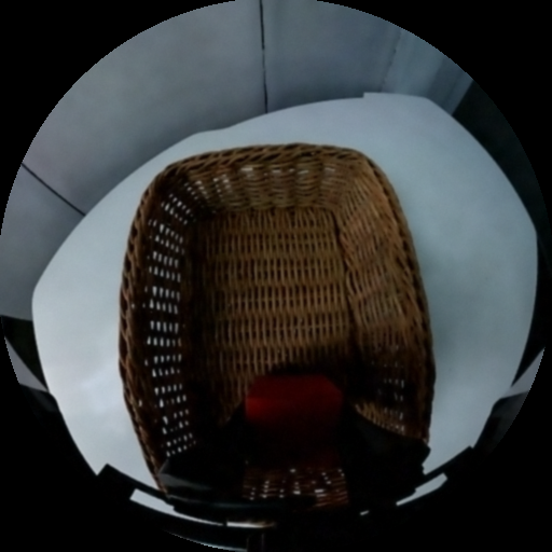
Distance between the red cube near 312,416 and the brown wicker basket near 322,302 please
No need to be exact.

0.09 meters

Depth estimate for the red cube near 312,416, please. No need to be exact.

0.08 meters

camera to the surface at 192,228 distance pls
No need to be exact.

0.16 meters

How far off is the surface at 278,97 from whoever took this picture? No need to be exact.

0.26 meters

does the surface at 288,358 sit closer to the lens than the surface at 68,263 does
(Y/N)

Y

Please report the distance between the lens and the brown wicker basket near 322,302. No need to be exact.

0.15 meters

